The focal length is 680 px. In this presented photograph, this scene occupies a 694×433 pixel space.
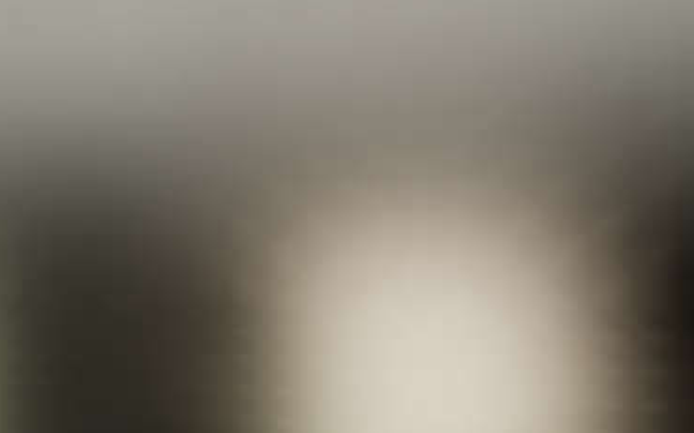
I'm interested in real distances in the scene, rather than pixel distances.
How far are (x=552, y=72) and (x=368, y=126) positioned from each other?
123 millimetres

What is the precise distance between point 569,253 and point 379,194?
0.425 feet

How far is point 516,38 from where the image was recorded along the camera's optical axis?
1.468ft

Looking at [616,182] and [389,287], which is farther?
[389,287]

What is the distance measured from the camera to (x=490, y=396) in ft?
1.46

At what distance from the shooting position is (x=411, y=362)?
45.6 centimetres

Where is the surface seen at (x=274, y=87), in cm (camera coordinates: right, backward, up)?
(-5.0, -48.2, 8.9)

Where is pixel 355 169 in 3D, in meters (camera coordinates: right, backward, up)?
(0.006, -0.468, 0.031)

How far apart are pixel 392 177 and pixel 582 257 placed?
0.13 metres

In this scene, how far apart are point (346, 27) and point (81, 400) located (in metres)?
0.34

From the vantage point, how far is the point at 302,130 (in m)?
0.48

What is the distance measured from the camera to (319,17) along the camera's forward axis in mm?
476

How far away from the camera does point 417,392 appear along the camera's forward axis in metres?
0.45

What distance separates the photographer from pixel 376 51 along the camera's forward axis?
18.39 inches

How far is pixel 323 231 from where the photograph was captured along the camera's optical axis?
0.47 m

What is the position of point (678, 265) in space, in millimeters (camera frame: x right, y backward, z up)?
(206, -422, -31)

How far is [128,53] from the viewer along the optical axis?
0.51 metres

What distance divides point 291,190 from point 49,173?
190mm

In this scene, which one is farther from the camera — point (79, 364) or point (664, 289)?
point (79, 364)

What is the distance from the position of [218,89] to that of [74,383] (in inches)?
9.68
